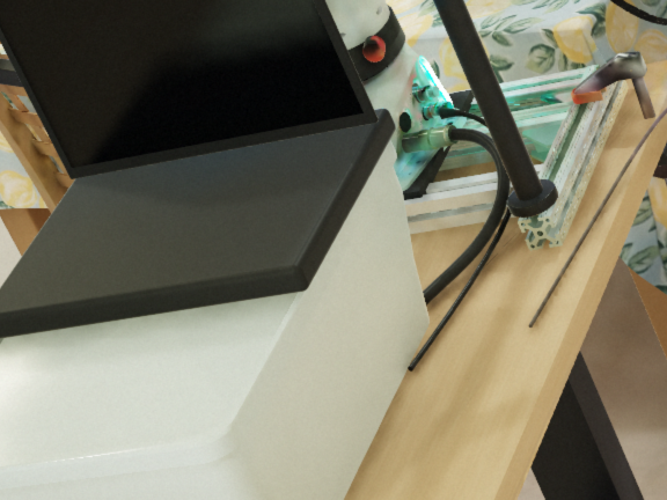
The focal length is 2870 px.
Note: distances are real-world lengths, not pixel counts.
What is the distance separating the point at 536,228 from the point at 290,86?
313 mm

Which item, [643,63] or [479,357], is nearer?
[479,357]

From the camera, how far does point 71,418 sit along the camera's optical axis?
2664 mm

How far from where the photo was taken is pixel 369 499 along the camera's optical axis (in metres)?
2.71

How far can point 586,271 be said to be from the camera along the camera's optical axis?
2.91 m

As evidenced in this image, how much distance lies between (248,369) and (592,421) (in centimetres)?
97.5

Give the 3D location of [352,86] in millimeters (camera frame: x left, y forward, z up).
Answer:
(-19, 2829, 162)

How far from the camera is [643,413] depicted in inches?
163.78

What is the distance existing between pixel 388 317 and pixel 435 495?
0.24m

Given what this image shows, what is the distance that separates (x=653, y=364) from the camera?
4257 millimetres

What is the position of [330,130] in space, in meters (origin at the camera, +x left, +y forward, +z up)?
(0.003, 2.870, 0.120)

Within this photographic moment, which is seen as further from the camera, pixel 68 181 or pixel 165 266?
pixel 68 181

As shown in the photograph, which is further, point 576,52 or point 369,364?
point 576,52

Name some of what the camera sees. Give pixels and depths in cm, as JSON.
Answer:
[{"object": "thick cord", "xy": [491, 220], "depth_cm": 301.1}]

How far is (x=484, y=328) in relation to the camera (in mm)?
2895

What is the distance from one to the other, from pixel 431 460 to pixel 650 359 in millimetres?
1588

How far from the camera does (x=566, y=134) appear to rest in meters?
3.09

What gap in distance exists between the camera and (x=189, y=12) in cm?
284.0
